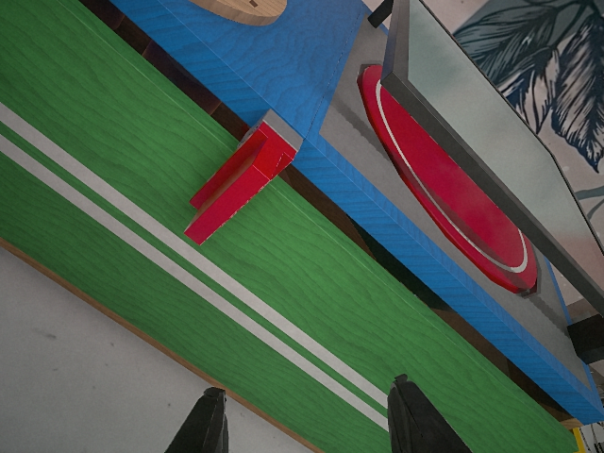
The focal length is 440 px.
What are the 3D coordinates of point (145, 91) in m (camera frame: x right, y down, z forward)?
(-0.052, -0.045, 0.147)

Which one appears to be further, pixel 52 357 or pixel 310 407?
pixel 310 407

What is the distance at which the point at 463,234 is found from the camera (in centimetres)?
21.5

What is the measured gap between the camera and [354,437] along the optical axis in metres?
0.251

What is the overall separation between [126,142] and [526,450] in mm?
237

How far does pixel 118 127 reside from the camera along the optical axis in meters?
0.158

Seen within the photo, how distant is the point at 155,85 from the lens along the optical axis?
0.476 feet

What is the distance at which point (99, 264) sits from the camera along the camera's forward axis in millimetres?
205

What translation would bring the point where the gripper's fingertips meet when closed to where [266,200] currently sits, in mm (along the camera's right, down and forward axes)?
(-14, -50, 65)

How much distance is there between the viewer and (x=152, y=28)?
0.473 ft

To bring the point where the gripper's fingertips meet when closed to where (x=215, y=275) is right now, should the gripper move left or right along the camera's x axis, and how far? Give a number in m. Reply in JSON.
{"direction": "left", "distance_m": 0.038}

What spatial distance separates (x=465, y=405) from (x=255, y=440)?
0.127 metres

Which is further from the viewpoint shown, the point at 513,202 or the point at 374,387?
the point at 374,387

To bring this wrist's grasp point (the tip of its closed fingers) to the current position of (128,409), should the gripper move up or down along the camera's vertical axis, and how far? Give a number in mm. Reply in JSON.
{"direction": "down", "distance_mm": 53}

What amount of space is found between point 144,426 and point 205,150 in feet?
0.509

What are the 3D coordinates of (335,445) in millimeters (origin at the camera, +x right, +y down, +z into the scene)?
(20, 129, 261)

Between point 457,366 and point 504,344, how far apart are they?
0.023 meters

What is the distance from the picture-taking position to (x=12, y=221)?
0.653 feet

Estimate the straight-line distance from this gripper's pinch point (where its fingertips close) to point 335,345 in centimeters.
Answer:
10.9

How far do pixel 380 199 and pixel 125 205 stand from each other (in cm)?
10.2

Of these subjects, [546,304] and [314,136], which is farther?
[546,304]

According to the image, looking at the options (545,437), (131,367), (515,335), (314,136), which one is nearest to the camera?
(314,136)

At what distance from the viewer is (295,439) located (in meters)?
0.284

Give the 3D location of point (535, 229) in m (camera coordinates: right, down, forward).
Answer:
(0.091, 0.001, 0.174)

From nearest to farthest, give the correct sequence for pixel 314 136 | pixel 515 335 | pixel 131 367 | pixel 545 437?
pixel 314 136, pixel 515 335, pixel 545 437, pixel 131 367

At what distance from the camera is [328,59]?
0.217 m

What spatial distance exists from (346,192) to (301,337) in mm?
78
